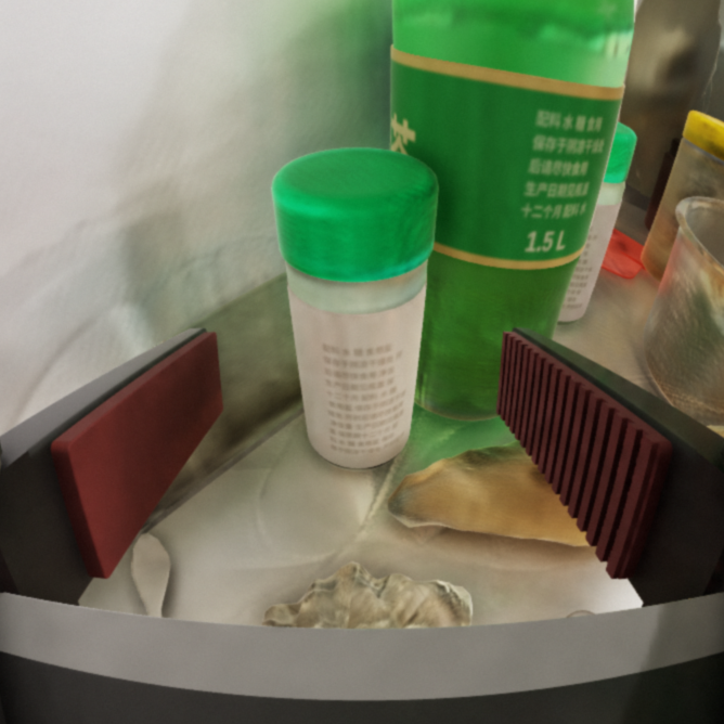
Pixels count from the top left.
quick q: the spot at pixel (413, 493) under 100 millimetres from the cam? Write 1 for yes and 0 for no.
0
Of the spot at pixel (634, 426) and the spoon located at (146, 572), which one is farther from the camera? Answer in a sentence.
Between the spoon located at (146, 572) and the spot at pixel (634, 426), the one lying at greater depth is the spoon located at (146, 572).
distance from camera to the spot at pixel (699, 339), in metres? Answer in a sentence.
The z-distance from the camera to the spot at pixel (699, 339) is 0.259 metres.
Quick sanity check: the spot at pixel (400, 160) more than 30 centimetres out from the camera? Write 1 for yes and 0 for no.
0
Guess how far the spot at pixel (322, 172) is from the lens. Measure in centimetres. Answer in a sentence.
The spot at pixel (322, 172) has a depth from the camera of 17.2 centimetres.
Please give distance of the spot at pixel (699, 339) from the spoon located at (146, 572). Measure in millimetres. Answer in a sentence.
The spot at pixel (699, 339) and the spoon located at (146, 572) sit about 354 millimetres from each other.
